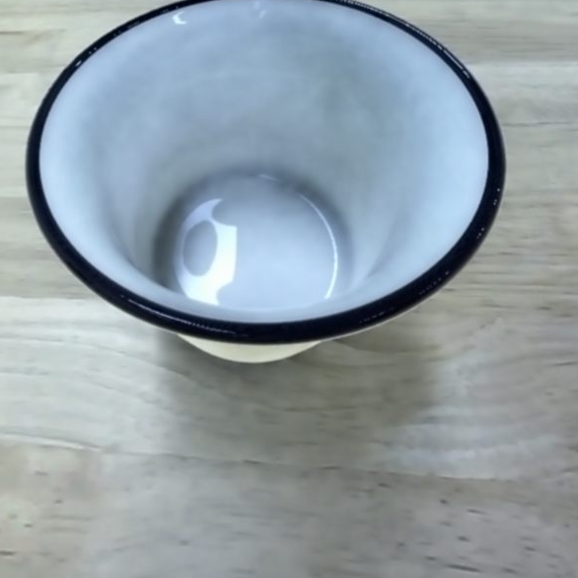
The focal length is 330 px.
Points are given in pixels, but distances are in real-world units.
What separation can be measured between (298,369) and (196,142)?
0.094 metres

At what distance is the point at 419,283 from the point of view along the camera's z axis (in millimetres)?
54

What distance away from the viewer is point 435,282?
2.14 inches

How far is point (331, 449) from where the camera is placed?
0.425 feet

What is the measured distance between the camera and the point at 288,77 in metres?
0.095

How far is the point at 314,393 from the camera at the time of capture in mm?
134

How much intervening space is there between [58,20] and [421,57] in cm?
27.4

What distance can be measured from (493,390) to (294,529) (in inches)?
3.19

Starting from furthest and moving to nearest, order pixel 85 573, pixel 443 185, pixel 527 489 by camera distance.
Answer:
pixel 527 489
pixel 85 573
pixel 443 185

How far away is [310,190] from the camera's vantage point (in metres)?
0.143

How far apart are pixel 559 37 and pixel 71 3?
1.143 feet

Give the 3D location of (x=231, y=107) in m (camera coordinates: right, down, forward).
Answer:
(-0.021, -0.067, 0.105)

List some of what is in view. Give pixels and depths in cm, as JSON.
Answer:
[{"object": "mug", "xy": [271, 189], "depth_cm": 14.3}]

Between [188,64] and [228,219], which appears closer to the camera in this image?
[188,64]

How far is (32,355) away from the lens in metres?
0.121

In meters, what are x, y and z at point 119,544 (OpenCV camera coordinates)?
(-0.054, 0.074, 0.113)

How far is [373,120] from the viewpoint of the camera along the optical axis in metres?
0.093

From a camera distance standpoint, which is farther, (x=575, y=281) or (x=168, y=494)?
(x=575, y=281)
